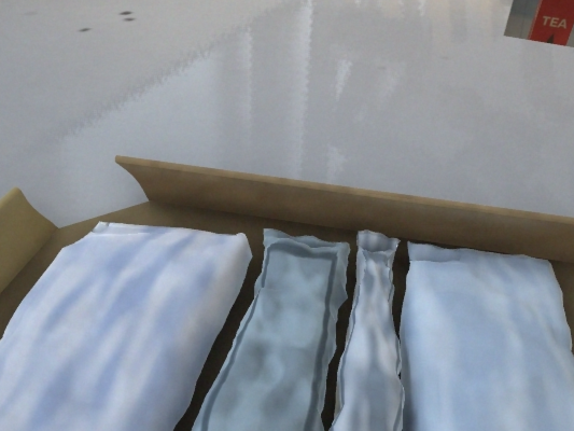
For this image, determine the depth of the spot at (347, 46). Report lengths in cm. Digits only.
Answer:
40.0
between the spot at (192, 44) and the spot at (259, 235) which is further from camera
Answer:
spot at (192, 44)
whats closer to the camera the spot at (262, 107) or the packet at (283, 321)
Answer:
packet at (283, 321)
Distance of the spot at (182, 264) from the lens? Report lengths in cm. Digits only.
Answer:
16.1
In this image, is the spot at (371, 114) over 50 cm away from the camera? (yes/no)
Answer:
no
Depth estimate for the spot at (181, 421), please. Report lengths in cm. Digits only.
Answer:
14.0
